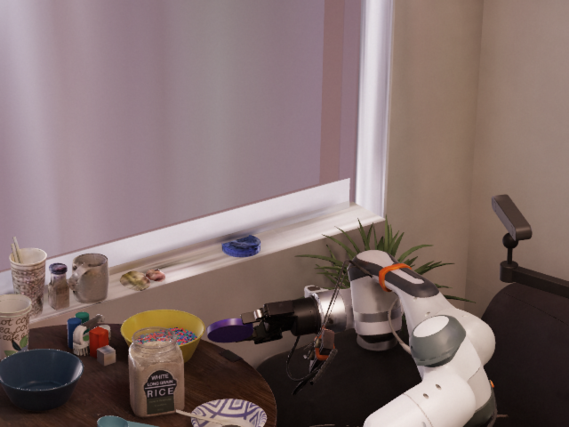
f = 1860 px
Depth-wise, the surface at (7,403) or the surface at (530,288): which comes first?
1: the surface at (530,288)
2: the surface at (7,403)
2

Can you tell how far the dark blue large bowl at (28,374) is from the camera?
1: 8.24m
2: 0.78m
3: 3.76m
4: 1.72m
3

I'm trying to tell which is farther from the camera, the small jar at (57,289) or the surface at (124,400).
1: the small jar at (57,289)
2: the surface at (124,400)
1

Give the depth of the small cube at (104,355) relative to the camera.
1: 3.84m
2: 6.65m
1

Check which of the tall patterned cup at (34,282) and the surface at (108,379) is farther from the camera.
1: the tall patterned cup at (34,282)
2: the surface at (108,379)
1

How far does the camera sit from the surface at (304,256)?
1: 4.83m
2: 6.81m
1

